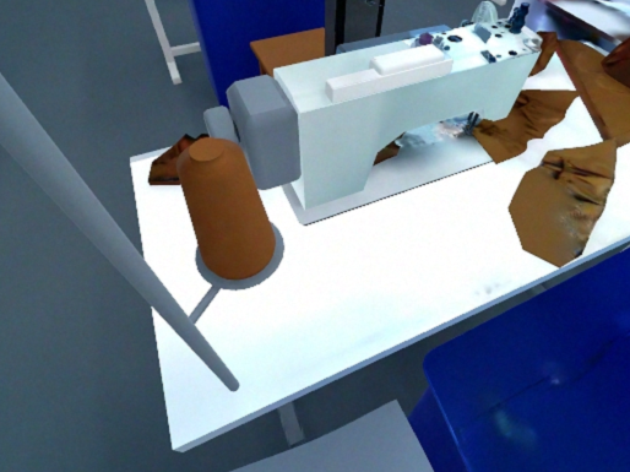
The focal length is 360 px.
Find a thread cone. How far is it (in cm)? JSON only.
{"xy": [232, 191], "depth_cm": 23.2}
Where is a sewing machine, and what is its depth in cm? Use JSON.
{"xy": [374, 85], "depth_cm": 47.1}
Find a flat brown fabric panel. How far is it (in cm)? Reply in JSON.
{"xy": [596, 83], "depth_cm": 83.7}
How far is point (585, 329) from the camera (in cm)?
58.7
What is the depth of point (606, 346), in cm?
57.1
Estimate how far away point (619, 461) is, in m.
0.478
